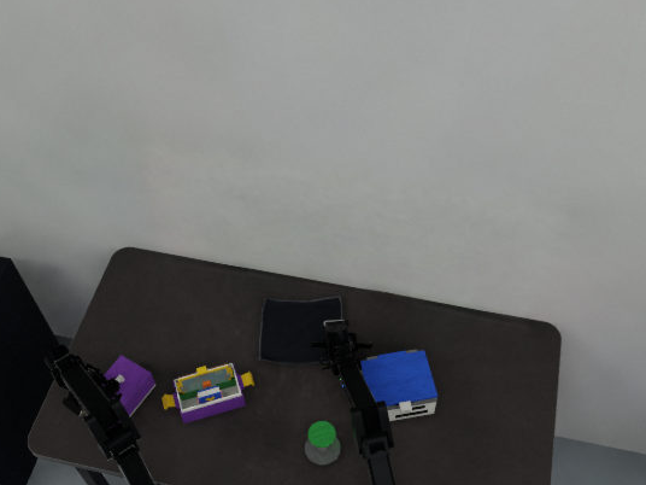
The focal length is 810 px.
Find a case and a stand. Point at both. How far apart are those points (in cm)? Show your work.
Case: pixel (191, 414), depth ≈ 220.4 cm
Stand: pixel (322, 453), depth ≈ 216.5 cm
Gap in the image plane ≈ 36.9 cm
Depth gap = 220.4 − 216.5 = 3.9 cm
Total distance = √(gap in the image plane² + depth gap²) = √(36.9² + 3.9²) = 37.1 cm
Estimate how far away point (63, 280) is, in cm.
290.0
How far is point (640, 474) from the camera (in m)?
2.883
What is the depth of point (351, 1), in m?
1.649
